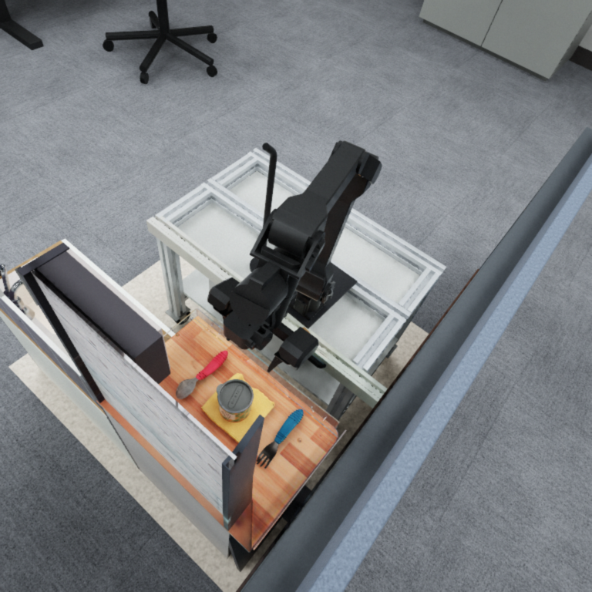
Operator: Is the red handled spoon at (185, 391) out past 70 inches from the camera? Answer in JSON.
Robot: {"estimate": false}
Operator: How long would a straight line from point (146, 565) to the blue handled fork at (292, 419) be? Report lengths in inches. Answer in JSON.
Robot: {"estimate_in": 26.2}
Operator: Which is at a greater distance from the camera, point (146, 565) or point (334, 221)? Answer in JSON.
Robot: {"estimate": "point (146, 565)"}
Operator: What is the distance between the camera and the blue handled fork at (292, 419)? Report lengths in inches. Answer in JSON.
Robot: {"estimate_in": 34.6}
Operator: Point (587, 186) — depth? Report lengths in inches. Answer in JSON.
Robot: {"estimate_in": 37.3}
